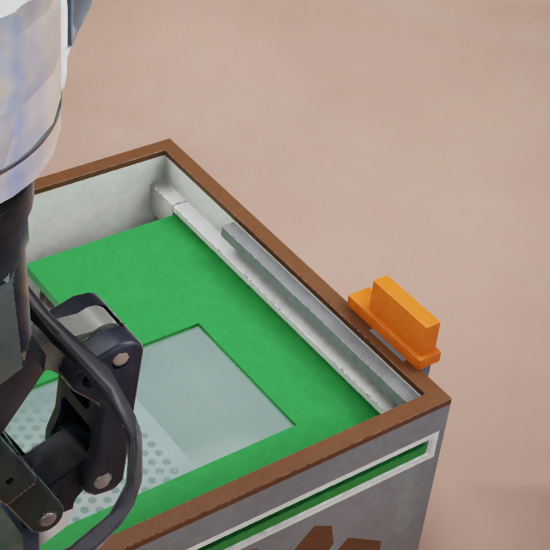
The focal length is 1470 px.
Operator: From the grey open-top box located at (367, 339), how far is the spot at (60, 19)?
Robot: 0.332 metres
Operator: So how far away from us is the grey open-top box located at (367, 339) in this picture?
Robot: 0.633 metres
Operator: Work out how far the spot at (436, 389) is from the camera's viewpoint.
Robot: 0.611 metres
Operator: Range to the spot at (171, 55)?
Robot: 1.046 metres
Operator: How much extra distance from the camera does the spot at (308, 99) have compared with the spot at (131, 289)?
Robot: 0.335 metres
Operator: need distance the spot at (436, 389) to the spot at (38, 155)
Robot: 0.319 metres
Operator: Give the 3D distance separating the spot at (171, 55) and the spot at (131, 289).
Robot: 0.400 metres
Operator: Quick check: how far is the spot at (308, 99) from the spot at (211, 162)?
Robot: 0.108 metres
